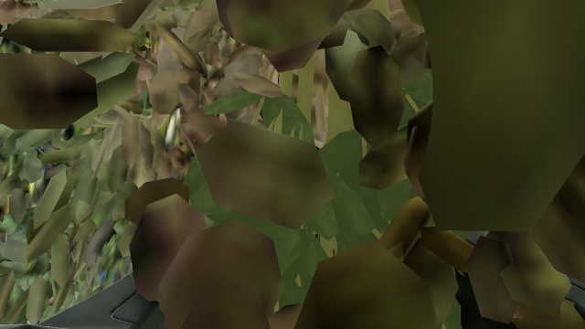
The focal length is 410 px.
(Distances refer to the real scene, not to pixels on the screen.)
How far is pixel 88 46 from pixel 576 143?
0.05m

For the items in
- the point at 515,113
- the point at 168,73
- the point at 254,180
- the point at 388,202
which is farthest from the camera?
the point at 168,73

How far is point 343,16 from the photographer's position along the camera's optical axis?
0.294 feet

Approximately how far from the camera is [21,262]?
312 mm

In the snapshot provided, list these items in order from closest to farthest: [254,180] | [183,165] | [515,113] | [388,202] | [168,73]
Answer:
[515,113], [254,180], [388,202], [168,73], [183,165]

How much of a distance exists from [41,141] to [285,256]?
296 millimetres

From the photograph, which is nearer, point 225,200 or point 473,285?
point 225,200

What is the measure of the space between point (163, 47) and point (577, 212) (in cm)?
24.0

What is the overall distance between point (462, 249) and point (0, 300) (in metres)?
0.22

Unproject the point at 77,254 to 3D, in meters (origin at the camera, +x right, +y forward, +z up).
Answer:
(-0.111, 0.209, -0.047)

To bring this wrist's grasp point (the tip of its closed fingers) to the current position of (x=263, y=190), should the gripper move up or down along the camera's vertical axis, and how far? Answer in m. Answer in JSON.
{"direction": "up", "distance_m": 0.018}

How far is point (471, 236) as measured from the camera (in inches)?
3.67

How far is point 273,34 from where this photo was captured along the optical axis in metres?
0.05

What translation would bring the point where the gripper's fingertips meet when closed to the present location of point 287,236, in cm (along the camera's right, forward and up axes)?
(-1.0, -1.6, 0.4)

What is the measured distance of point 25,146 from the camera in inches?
12.44

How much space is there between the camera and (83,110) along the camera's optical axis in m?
0.06

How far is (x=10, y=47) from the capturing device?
0.45 metres

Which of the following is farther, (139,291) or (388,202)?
(388,202)

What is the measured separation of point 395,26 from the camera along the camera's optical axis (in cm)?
19.0

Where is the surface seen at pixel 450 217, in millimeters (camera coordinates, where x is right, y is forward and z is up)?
(7, 18, -2)

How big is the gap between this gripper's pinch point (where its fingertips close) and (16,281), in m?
0.30

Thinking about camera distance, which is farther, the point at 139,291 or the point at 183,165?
the point at 183,165

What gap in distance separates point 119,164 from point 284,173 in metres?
0.22

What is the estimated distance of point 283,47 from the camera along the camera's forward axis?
48mm

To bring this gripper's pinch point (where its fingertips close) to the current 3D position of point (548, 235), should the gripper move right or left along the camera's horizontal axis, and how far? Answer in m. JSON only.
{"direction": "right", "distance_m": 0.027}

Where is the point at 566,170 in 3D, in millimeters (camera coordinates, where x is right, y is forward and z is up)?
(13, 19, 0)

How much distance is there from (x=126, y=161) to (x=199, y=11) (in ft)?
0.33
